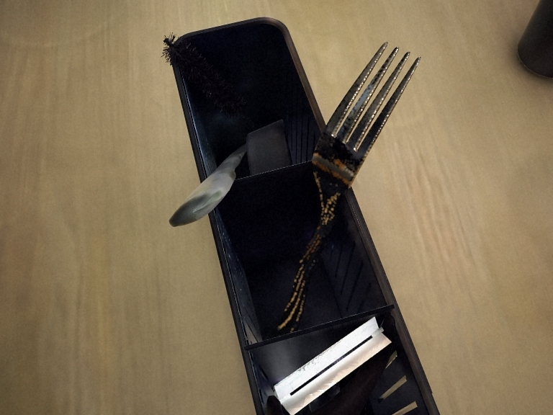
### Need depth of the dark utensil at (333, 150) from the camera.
22.3cm

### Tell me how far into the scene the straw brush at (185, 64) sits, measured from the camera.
26.9cm

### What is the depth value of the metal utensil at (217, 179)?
18.1cm

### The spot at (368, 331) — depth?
20.3cm

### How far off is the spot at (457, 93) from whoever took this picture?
38.6cm

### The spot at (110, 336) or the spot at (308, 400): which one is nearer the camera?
the spot at (308, 400)

